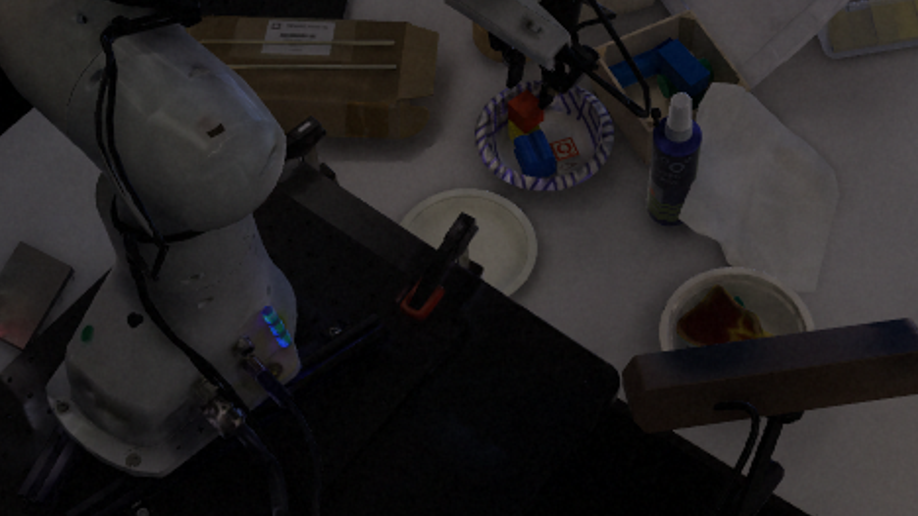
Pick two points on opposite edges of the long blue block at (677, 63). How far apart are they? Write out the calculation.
Real span: about 6.8 cm
Opposite edges: (661, 47), (703, 90)
Apparent span = sqrt((703 - 661)^2 + (90 - 47)^2) = 60 px
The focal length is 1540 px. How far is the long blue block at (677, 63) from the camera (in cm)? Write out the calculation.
Depth = focal length * real span / apparent span = 1540 * 6.8 / 60 = 174.5 cm
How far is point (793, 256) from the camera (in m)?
1.652
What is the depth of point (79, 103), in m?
1.040
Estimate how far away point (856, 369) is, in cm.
83.7
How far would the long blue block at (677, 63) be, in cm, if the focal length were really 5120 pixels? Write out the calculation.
Depth = focal length * real span / apparent span = 5120 * 6.8 / 60 = 580.3 cm
